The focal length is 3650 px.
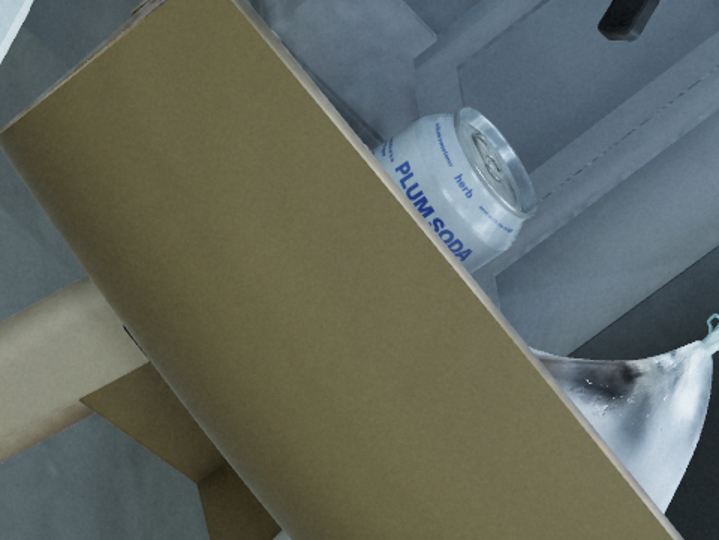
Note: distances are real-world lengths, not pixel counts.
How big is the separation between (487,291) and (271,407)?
1975 mm

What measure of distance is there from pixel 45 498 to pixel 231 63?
1.384 m

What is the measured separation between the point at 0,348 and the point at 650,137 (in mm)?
1869

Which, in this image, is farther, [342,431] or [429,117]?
[429,117]

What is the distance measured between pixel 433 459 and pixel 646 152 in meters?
1.971

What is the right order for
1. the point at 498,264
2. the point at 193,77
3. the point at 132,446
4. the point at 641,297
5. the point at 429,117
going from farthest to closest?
1. the point at 498,264
2. the point at 641,297
3. the point at 132,446
4. the point at 429,117
5. the point at 193,77

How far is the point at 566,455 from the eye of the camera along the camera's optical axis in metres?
1.372

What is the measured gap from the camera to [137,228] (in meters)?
1.386

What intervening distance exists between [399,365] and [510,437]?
0.050 meters

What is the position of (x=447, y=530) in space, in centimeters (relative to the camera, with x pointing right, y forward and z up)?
(3.3, 138.8, -9.9)

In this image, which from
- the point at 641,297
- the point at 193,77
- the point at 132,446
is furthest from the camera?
the point at 641,297

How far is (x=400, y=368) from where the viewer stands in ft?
4.504

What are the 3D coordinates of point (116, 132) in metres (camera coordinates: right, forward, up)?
(-0.091, 1.372, 0.051)

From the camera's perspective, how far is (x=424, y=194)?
4.928 feet

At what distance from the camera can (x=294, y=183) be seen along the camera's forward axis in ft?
4.464

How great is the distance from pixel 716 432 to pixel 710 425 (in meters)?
0.013

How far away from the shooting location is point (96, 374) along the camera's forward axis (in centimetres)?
154.4

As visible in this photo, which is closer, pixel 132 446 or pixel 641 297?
pixel 132 446

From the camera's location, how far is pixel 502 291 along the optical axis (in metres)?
3.355

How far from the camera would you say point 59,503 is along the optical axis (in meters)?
2.715

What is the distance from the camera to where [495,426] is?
137.3 cm

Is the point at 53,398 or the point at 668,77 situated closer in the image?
the point at 53,398

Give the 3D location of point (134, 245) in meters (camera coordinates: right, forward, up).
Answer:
(-0.086, 1.391, 0.009)
